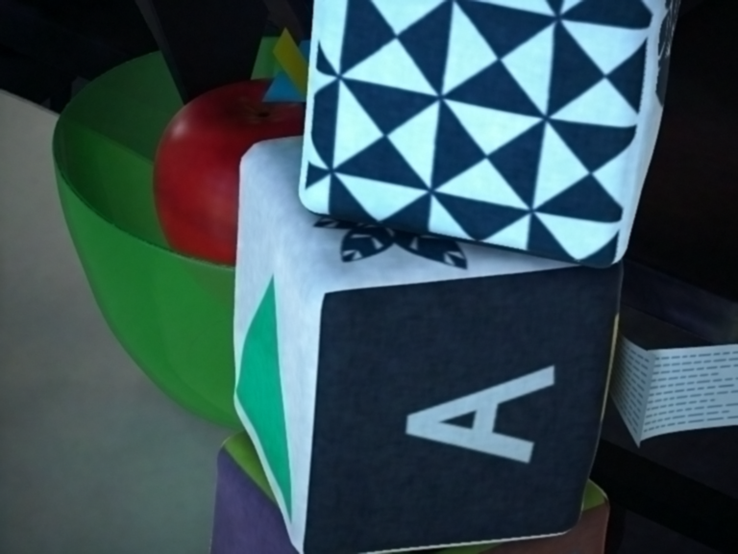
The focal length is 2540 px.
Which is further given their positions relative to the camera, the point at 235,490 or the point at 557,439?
the point at 235,490

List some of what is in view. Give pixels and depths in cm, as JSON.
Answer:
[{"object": "plush cube", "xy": [426, 410], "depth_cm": 61.3}]

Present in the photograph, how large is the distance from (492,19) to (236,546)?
0.181m

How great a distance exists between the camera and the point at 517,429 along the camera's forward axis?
62.2 cm

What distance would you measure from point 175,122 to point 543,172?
0.228 meters

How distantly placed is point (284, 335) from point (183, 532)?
166 mm

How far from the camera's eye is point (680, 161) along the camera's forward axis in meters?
1.027

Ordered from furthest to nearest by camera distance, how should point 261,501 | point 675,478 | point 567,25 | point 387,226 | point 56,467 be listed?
1. point 675,478
2. point 56,467
3. point 261,501
4. point 387,226
5. point 567,25

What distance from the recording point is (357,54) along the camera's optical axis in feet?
1.922

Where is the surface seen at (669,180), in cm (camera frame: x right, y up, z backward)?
(12.0, 3.9, -101.3)

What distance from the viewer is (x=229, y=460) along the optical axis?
677 millimetres

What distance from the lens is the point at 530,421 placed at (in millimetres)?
622

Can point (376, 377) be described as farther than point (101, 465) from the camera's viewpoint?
No

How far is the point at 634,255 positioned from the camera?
3.155ft

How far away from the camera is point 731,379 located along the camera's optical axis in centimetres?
62.5

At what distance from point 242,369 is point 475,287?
0.090 metres

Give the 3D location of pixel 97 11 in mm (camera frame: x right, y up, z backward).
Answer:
(-118, 115, -1101)

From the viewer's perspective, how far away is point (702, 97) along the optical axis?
3.529 ft
